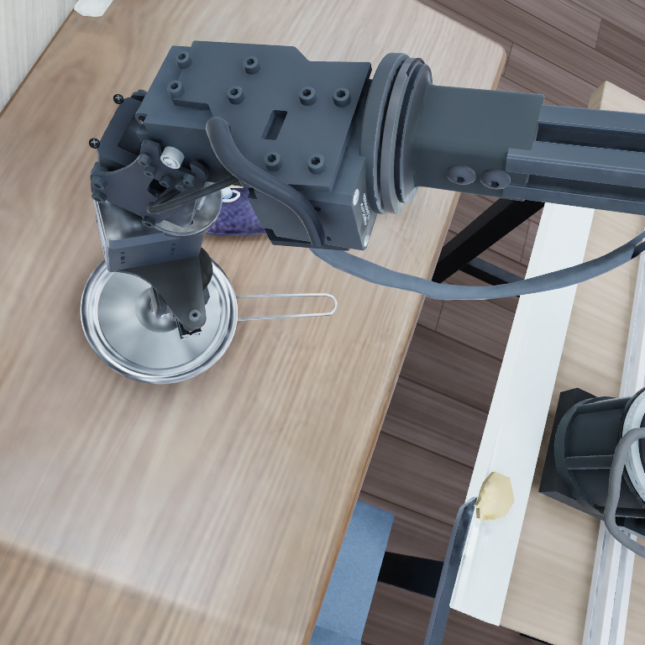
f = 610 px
> Need depth of the silver pot at pixel 216,355 from the camera. Round it.
0.41 metres
> Is point 205,563 at a shallower depth than point 631,343? (yes/no)
Yes
> Guess how far point 495,4 is from the lens. Round it.
1.60 metres
> Please tell me whether point 641,344 or point 277,500 is farther from the camera.
Point 641,344
> What distance separates point 616,8 from the camera? Round it.
1.73 metres
> What's the distance from my viewpoint to point 627,19? Round it.
1.73 metres
> need distance the silver pot at pixel 216,355 to point 495,4
Round it.
1.55 metres
